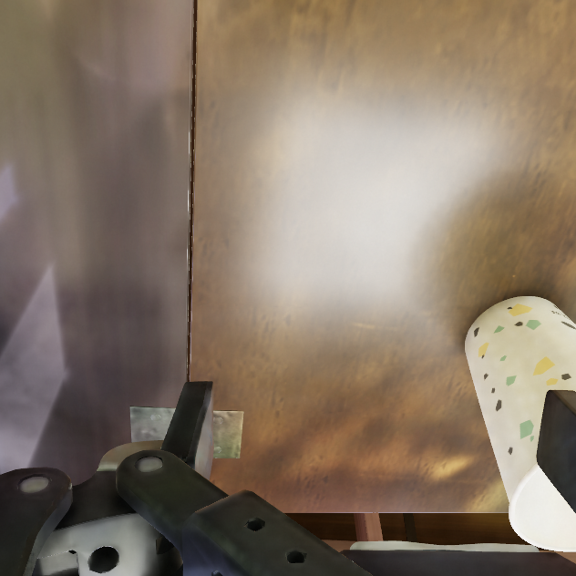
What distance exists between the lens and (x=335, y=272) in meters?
0.328

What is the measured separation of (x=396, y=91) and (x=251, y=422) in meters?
0.215

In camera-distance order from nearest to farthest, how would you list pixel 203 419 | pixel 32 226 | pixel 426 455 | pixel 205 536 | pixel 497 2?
pixel 205 536 → pixel 203 419 → pixel 497 2 → pixel 32 226 → pixel 426 455

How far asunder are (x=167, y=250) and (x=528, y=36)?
194 mm

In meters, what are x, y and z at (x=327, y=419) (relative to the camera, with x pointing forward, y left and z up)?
(0.388, -0.025, -0.083)

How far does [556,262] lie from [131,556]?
0.959 ft

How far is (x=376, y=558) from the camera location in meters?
0.092

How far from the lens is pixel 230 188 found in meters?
0.298

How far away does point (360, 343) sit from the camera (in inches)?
14.01

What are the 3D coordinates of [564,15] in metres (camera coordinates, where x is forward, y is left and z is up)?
(0.265, -0.119, 0.117)

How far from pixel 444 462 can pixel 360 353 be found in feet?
0.391

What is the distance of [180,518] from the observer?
0.095m

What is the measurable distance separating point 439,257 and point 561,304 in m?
0.084

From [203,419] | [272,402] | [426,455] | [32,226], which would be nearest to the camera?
[203,419]

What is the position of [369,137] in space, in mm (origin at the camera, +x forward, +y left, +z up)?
(289, -38, 70)

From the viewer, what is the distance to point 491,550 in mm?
95

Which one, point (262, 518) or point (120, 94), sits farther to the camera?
point (120, 94)

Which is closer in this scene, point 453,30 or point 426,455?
point 453,30

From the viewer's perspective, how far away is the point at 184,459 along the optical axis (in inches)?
4.66

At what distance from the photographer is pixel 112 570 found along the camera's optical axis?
107 mm

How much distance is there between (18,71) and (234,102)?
3.60 inches

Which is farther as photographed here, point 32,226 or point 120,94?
point 32,226

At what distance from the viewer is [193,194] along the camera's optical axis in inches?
11.75
